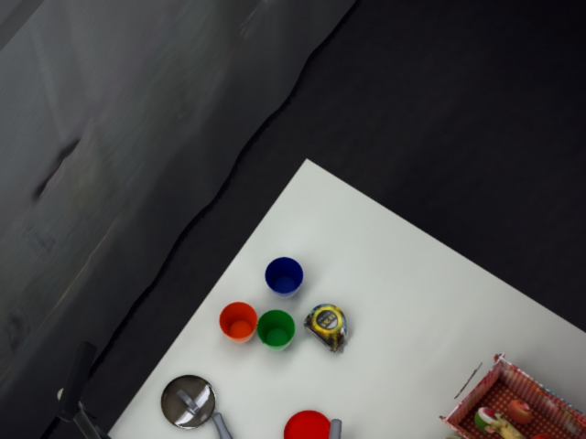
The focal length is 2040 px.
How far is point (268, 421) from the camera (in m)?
4.111
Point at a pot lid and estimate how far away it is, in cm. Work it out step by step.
Position in the image: (194, 392)
Opposite edges: (161, 401), (217, 401)
Apparent span = 217 - 161 = 56 px
True span: about 11.3 cm
Distance = focal length * true span / apparent span = 2040 * 11.3 / 56 = 411.6 cm
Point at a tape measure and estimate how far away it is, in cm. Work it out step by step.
Position in the image: (334, 320)
Opposite edges: (312, 309), (345, 339)
Apparent span = sqrt((345 - 312)^2 + (339 - 309)^2) = 45 px
True span: about 9.2 cm
Distance = focal length * true span / apparent span = 2040 * 9.2 / 45 = 417.1 cm
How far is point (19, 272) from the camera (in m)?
4.016
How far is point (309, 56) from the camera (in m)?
5.213
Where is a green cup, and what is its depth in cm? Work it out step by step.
Position in the image: (280, 329)
Opposite edges: (262, 315), (289, 342)
Apparent span = sqrt((289 - 262)^2 + (342 - 315)^2) = 38 px
True span: about 8.1 cm
Distance = focal length * true span / apparent span = 2040 * 8.1 / 38 = 434.8 cm
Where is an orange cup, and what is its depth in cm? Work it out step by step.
Position in the image: (232, 321)
Opposite edges: (229, 338), (247, 303)
Apparent span = sqrt((247 - 229)^2 + (338 - 303)^2) = 39 px
True span: about 8.1 cm
Distance = focal length * true span / apparent span = 2040 * 8.1 / 39 = 423.7 cm
